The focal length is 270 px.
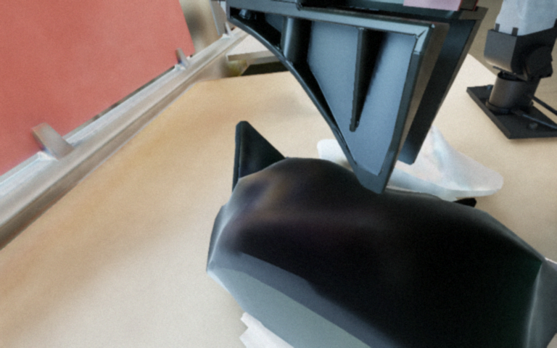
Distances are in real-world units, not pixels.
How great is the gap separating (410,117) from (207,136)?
0.603 metres

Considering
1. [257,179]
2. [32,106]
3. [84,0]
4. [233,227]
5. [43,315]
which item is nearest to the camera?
[233,227]

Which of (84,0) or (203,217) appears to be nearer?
(203,217)

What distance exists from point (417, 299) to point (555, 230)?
31.3cm

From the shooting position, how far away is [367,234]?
0.506ft

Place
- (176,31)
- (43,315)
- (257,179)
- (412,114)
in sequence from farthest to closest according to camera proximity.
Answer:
(176,31)
(43,315)
(257,179)
(412,114)

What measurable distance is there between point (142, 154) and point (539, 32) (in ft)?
2.552

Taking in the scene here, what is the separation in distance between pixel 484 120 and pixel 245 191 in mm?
514

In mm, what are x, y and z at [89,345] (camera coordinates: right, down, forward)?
(-210, 191, 301)

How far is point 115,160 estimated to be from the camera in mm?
646

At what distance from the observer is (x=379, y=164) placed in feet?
0.431

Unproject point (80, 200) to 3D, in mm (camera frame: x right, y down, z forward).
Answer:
(-391, 52, 535)

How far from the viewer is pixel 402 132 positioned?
113mm

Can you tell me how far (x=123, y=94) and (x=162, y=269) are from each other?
0.615 meters

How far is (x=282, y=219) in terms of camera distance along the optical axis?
0.632 feet

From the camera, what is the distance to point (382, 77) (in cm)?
11.4

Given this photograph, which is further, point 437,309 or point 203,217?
point 203,217

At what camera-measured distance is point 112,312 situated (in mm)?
328

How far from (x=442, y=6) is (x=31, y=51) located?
744mm

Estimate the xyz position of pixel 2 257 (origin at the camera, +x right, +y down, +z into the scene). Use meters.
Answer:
(-0.449, 0.136, 0.440)

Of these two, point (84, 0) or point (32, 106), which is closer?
point (32, 106)

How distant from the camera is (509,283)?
126mm

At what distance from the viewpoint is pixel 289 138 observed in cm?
58.9
